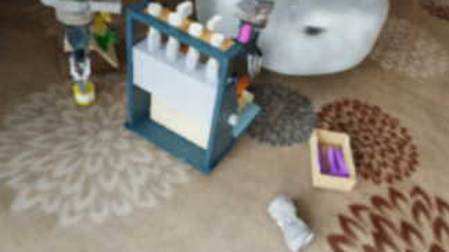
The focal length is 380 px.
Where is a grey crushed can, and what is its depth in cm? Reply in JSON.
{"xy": [293, 229], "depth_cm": 78.0}
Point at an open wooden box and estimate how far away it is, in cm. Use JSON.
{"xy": [337, 140], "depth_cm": 104.3}
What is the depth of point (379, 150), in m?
1.08
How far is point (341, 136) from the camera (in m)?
1.03
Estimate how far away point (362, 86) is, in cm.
129.2
